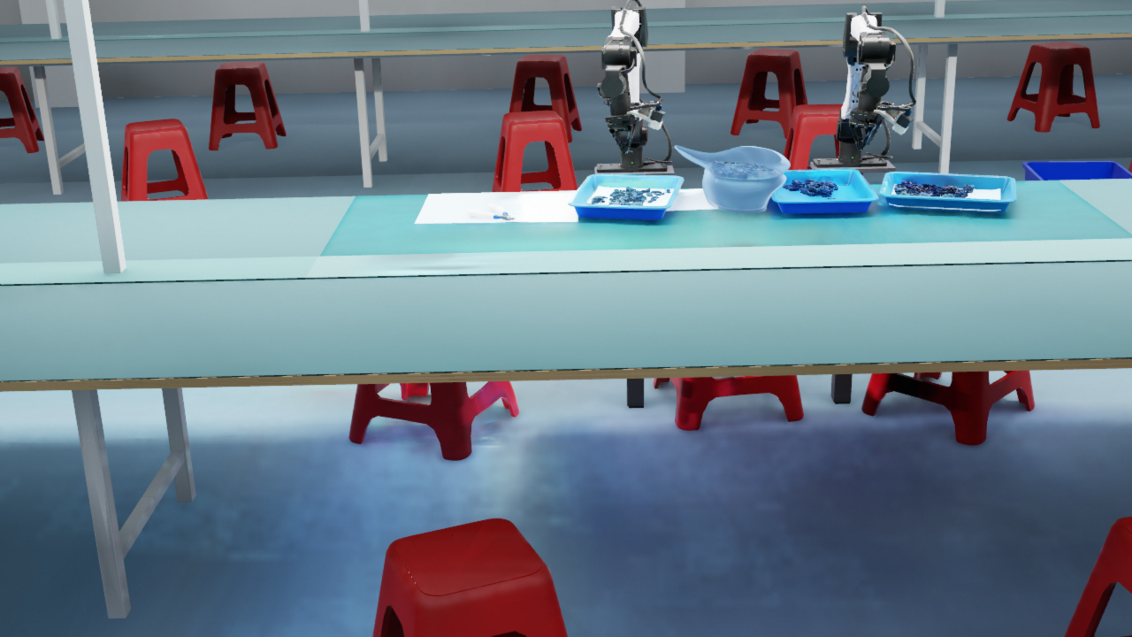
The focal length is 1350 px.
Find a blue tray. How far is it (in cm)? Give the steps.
Position in the image: (643, 211)
Endpoints: (572, 195), (675, 198)
Size in the image = √((675 − 572)² + (198 − 195)²) = 103 px
True size ≈ 26.4 cm
Depth = focal length × true size / size in the image = 1350 × 26.4 / 103 = 346.0 cm
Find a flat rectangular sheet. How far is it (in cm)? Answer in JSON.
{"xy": [451, 209], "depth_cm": 352.2}
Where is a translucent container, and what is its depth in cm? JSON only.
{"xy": [730, 188], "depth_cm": 339.8}
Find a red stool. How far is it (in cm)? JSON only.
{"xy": [452, 407], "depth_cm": 374.6}
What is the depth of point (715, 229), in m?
3.29
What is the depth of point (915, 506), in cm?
344.9
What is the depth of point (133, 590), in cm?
315.9
